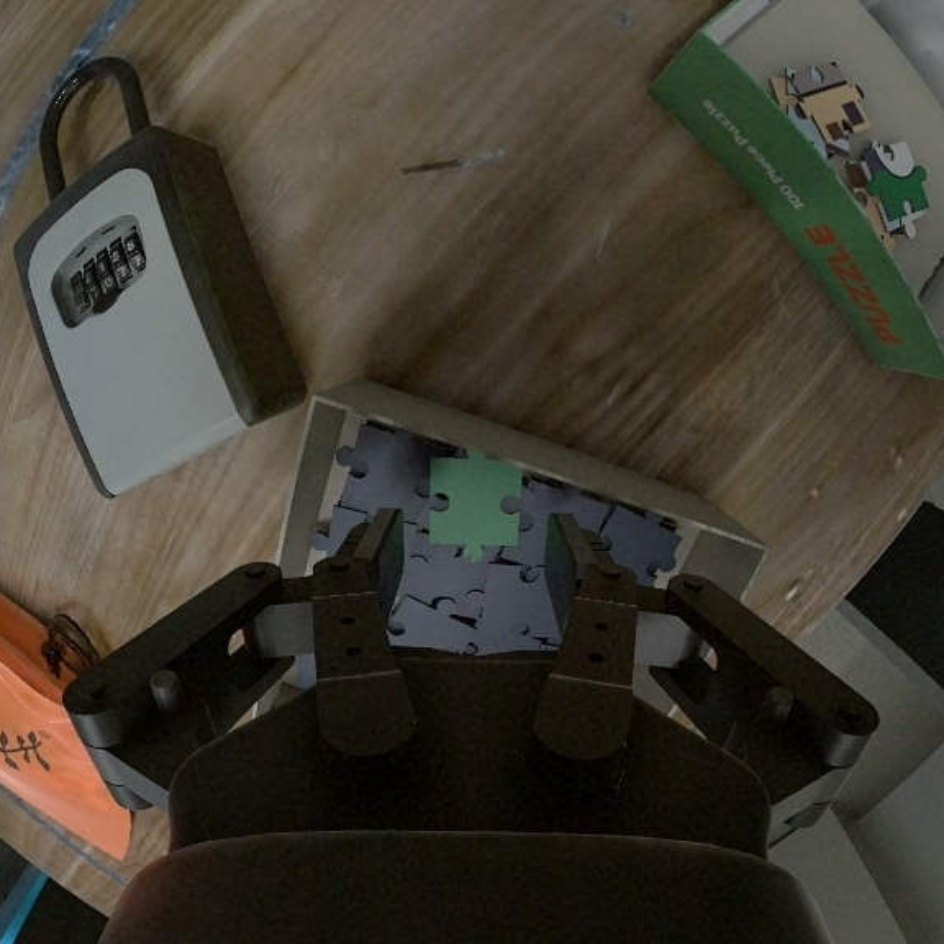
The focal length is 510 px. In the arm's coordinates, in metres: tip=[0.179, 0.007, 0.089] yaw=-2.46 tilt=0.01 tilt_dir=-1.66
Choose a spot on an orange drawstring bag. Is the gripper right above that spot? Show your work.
Orange drawstring bag: at (0, 721)
Going straight down, the gripper lands at: (475, 510)
Offset right in the image ≈ -0.304 m
Offset up in the image ≈ -0.158 m
Image right, in the arm's axes = (cos(yaw), sin(yaw)) = (cos(-2.46), sin(-2.46)) = (-0.777, -0.630)
Image up, in the arm's axes = (-sin(yaw), cos(yaw)) = (0.630, -0.777)
Move = offset right × image right + offset up × image up = -0.304 × (-0.777, -0.630) + (-0.158) × (0.630, -0.777) = (0.137, 0.314) m
Target = tip + move = (0.179, 0.007) + (0.137, 0.314) = (0.316, 0.321) m
Distance to move = √(0.137² + 0.314²) = 0.343 m
Lined up (within 0.02 m)? 0.343 ≥ 0.02, so no
